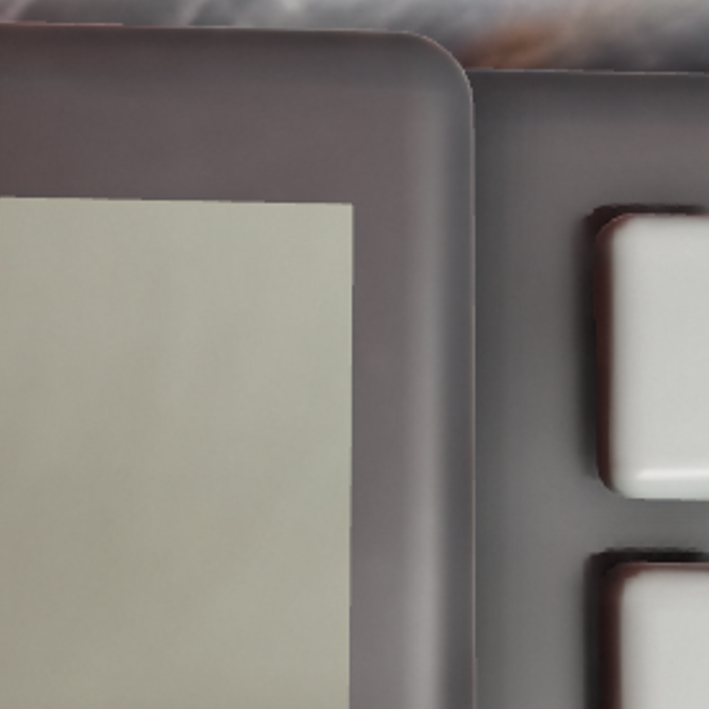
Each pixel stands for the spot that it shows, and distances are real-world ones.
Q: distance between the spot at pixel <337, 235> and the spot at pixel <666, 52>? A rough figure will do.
5 cm
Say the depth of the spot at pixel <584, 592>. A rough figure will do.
10 cm
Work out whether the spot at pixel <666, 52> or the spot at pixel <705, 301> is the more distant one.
The spot at pixel <666, 52>
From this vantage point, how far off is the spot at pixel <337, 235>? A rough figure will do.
9 cm
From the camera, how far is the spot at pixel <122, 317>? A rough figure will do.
9 cm
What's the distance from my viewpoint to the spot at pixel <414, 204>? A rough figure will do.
9 cm
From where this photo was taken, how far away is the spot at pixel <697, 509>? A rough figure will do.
10 cm
